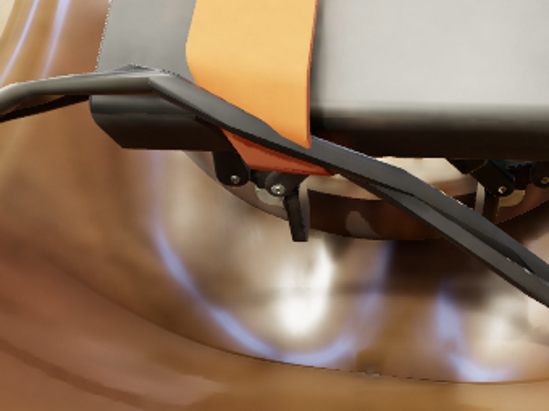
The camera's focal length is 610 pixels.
Need depth of point (5, 107) from the camera. Say it as you would aloud.
Answer: One hundred forty millimetres
Say how much deeper point (452, 410) sits than point (452, 15). Say it as you would aloud.
Answer: One hundred thirty-eight millimetres
i need the depth for point (441, 221)
Say it as you would aloud.
Answer: One hundred thirty-one millimetres
How far is point (96, 402) from me, looking through this camera? Say it as you would aloud.
Answer: One hundred ninety-three millimetres
How do point (142, 121) and point (357, 232) compare, which is closer to the camera?
Answer: Point (142, 121)
how far point (142, 121) from point (96, 402)
Say it as you would aloud.
Answer: Ninety-six millimetres
